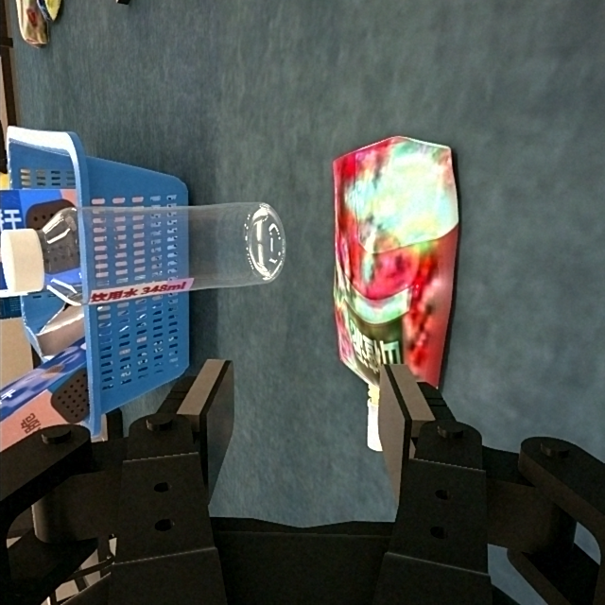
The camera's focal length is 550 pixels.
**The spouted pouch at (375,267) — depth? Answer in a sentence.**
From where the picture was taken, the spouted pouch at (375,267) is about 28.2 cm away.

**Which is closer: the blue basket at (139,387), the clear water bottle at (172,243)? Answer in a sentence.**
Between the blue basket at (139,387) and the clear water bottle at (172,243), the one that comes first in depth is the clear water bottle.

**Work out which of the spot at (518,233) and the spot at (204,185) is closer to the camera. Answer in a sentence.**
Of the spot at (518,233) and the spot at (204,185), the one in front from the camera's view is the spot at (518,233).

